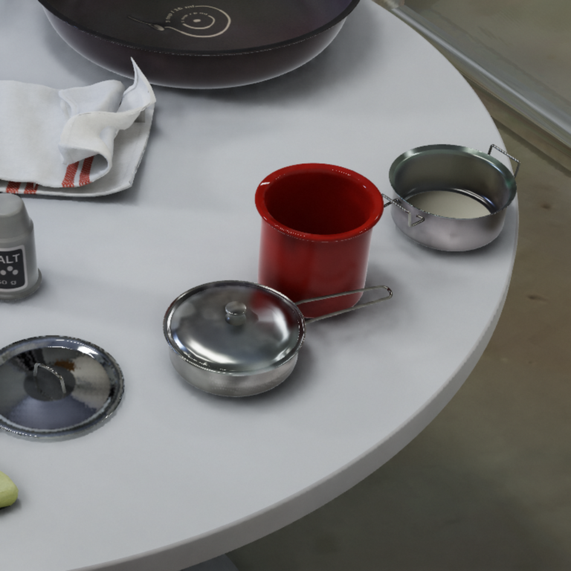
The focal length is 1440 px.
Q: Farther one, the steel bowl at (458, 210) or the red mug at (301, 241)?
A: the steel bowl
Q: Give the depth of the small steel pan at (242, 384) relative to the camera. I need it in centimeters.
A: approx. 96.2 cm
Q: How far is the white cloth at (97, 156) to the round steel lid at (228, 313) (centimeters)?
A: approx. 23.9 cm
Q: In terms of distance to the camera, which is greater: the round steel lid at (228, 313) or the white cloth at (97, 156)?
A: the white cloth
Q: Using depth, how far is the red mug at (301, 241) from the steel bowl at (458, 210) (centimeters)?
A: approx. 20.7 cm
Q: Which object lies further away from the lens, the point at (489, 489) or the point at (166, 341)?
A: the point at (489, 489)
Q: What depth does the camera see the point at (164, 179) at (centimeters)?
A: approx. 116.3 cm
